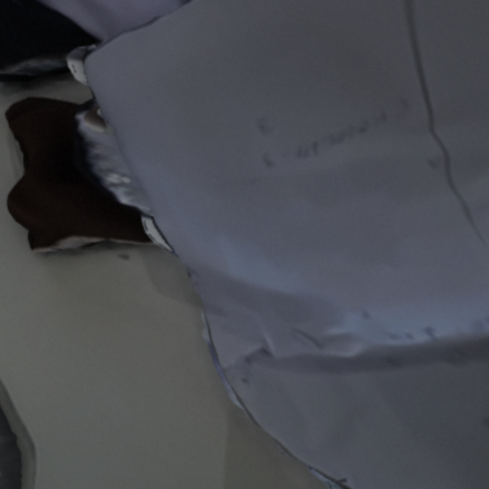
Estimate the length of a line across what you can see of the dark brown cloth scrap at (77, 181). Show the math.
Actual size ≈ 7.3 cm
Endpoints: (71, 100), (83, 247)
Apparent size = sqrt((83 - 71)^2 + (247 - 100)^2) = 147 px
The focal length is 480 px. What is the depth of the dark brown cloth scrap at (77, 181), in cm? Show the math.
Distance = focal length * actual size / apparent size = 480 * 7.3 / 147 = 23.8 cm
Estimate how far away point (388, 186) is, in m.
0.19
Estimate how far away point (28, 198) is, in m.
0.24
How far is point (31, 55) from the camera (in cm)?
23.4
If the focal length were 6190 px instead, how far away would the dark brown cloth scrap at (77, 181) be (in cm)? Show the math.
Distance = focal length * actual size / apparent size = 6190 * 7.3 / 147 = 307.4 cm
